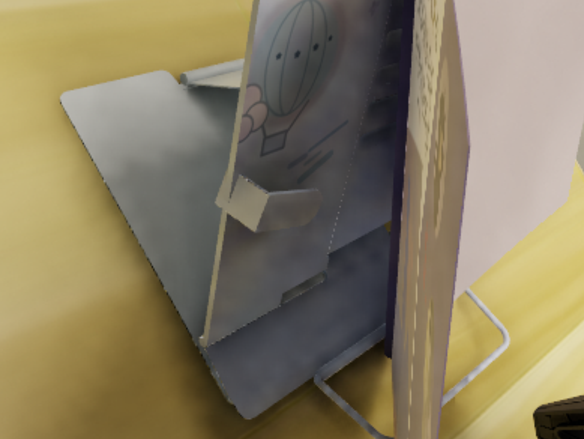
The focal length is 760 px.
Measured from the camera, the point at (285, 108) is 27.2 cm away.
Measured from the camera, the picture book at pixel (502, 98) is 36.0 cm away.
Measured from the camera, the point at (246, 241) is 29.8 cm away.
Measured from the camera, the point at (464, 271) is 40.4 cm away.
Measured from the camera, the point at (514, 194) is 41.6 cm away.
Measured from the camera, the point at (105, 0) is 37.1 cm away.
